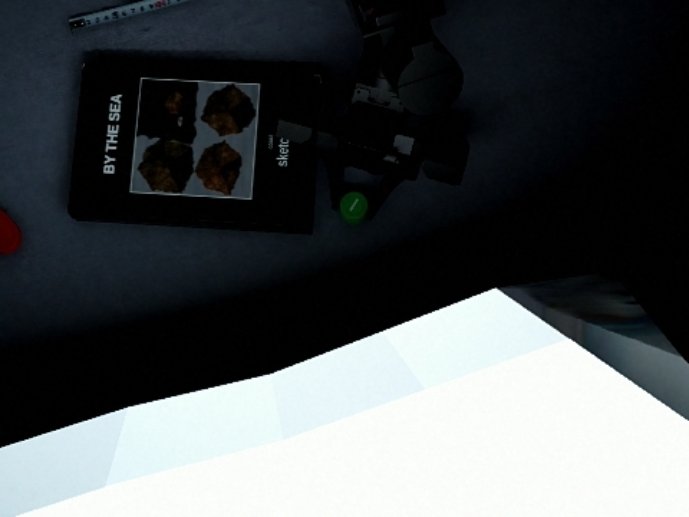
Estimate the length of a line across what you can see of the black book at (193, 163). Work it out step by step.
Actual size ≈ 16.4 cm
Edge pixels: (190, 226), (199, 70)
Size in the image = √((199 − 190)² + (226 − 70)²) = 156 px
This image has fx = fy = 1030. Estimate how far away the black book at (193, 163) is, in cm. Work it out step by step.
Depth = focal length × actual size / size in the image = 1030 × 16.4 / 156 = 108.3 cm
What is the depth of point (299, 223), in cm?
102.5
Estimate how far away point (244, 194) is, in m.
1.034
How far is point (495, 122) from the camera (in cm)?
107.2
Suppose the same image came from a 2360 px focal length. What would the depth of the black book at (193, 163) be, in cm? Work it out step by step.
Depth = focal length × actual size / size in the image = 2360 × 16.4 / 156 = 248.1 cm
